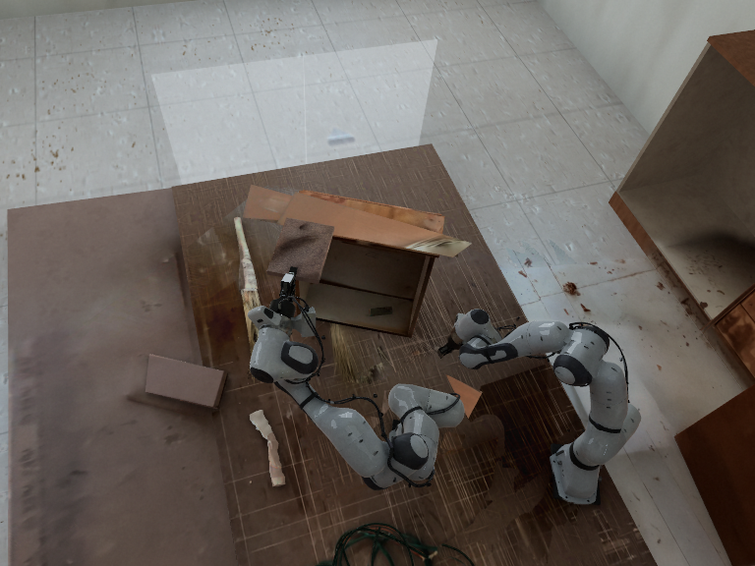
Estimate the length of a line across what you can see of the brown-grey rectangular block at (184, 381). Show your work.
Actual size ≈ 15.4 cm
Opposite edges: (180, 400), (189, 362)
Size in pixels = √((189 - 180)² + (400 - 362)²) = 39 px
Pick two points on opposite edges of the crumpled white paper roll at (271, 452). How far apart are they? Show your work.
Actual size ≈ 29.5 cm
Opposite edges: (257, 410), (282, 485)
Size in pixels = √((282 - 257)² + (485 - 410)²) = 79 px
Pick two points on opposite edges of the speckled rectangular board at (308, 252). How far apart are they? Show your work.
Actual size ≈ 16.1 cm
Opposite edges: (276, 243), (326, 257)
Size in pixels = √((326 - 276)² + (257 - 243)²) = 52 px
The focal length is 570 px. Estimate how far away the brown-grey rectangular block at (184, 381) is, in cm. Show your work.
Distance = focal length · actual size / size in pixels = 570 · 15.4 / 39 = 225.1 cm
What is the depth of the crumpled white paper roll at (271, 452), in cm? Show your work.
Distance = focal length · actual size / size in pixels = 570 · 29.5 / 79 = 212.8 cm
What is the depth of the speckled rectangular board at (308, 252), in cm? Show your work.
Distance = focal length · actual size / size in pixels = 570 · 16.1 / 52 = 176.5 cm
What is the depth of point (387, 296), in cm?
252.0
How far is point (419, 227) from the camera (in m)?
1.985
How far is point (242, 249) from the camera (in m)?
2.588
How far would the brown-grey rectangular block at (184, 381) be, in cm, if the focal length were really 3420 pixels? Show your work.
Distance = focal length · actual size / size in pixels = 3420 · 15.4 / 39 = 1350.5 cm
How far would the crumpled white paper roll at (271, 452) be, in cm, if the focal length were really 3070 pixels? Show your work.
Distance = focal length · actual size / size in pixels = 3070 · 29.5 / 79 = 1146.4 cm
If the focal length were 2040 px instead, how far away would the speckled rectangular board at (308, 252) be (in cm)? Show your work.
Distance = focal length · actual size / size in pixels = 2040 · 16.1 / 52 = 631.6 cm
